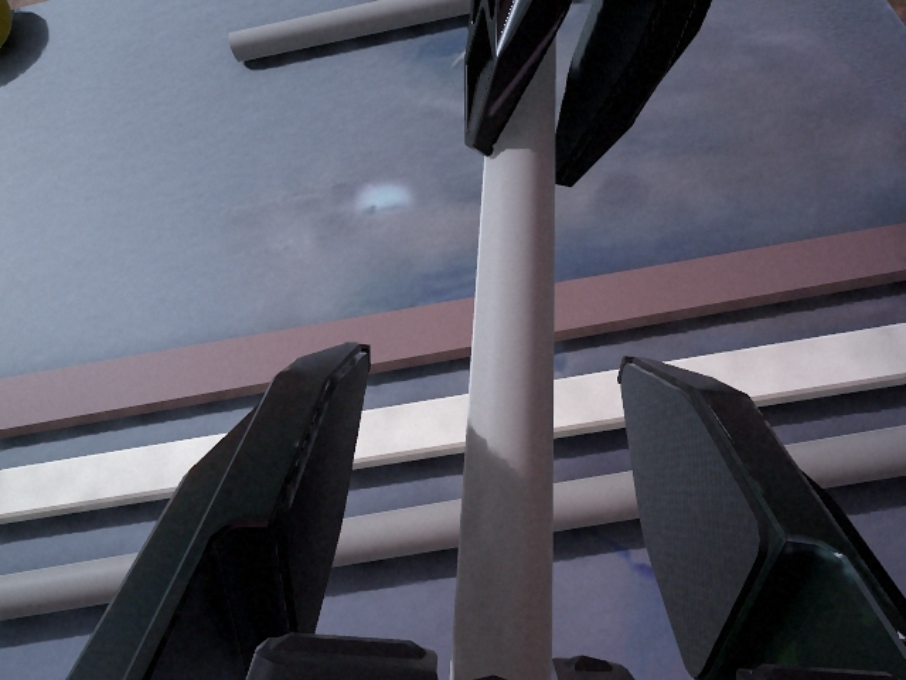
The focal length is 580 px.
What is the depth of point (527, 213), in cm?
11.6
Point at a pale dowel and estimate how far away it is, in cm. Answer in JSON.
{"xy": [497, 496], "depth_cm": 9.5}
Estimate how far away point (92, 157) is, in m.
0.327
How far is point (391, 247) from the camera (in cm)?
27.1
